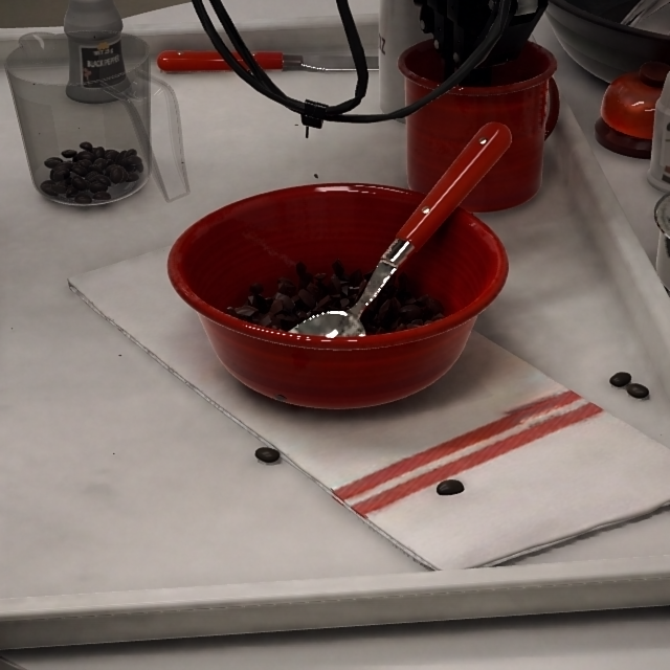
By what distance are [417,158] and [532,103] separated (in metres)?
0.075

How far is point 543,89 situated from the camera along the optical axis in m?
1.022

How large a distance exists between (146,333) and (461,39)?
0.248 metres

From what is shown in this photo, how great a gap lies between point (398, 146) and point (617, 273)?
22.3cm

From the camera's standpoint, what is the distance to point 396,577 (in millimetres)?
707

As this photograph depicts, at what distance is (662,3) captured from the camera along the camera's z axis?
1264 mm

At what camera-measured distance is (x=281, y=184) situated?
107.9cm

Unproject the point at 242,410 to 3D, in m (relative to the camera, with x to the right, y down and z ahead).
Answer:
(-0.044, 0.036, 0.856)

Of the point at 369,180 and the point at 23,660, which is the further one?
the point at 369,180

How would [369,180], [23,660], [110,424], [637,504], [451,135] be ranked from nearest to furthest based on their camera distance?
[23,660] < [637,504] < [110,424] < [451,135] < [369,180]

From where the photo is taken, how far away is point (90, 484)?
0.812 meters

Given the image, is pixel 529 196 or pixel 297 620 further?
pixel 529 196

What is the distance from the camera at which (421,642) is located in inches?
28.47

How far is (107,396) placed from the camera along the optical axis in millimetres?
876

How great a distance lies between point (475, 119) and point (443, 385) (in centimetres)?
19.9

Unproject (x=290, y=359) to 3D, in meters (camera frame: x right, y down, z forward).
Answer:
(-0.020, 0.011, 0.820)

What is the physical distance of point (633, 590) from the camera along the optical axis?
72.7 cm
